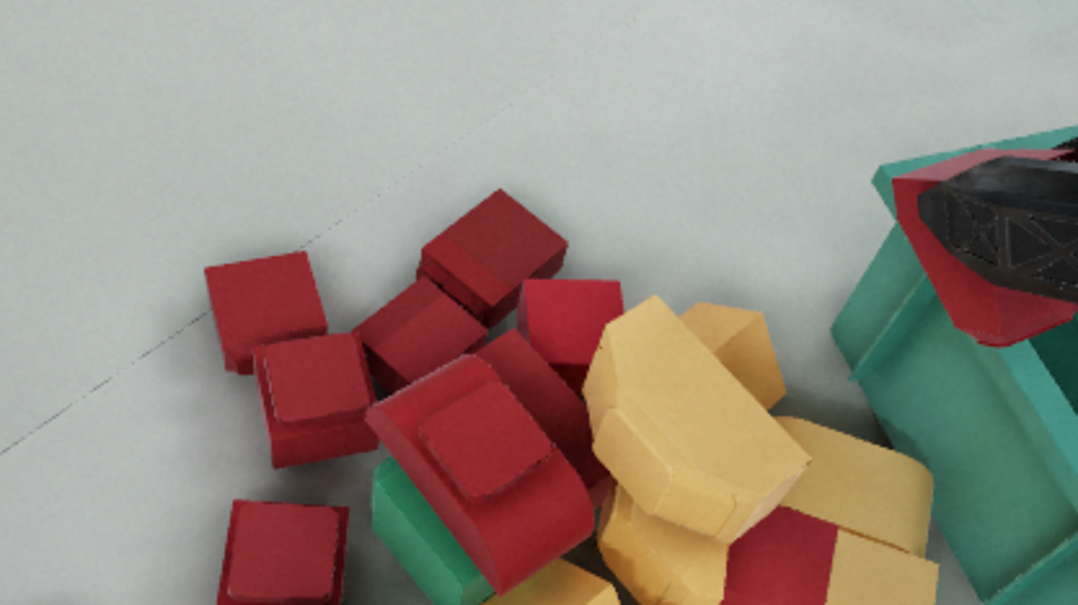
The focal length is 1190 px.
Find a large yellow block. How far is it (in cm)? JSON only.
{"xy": [650, 440], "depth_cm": 31.2}
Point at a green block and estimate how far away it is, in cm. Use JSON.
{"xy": [404, 508], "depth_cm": 32.1}
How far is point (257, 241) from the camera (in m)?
0.396
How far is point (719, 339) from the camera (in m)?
0.374
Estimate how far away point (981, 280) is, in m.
0.288
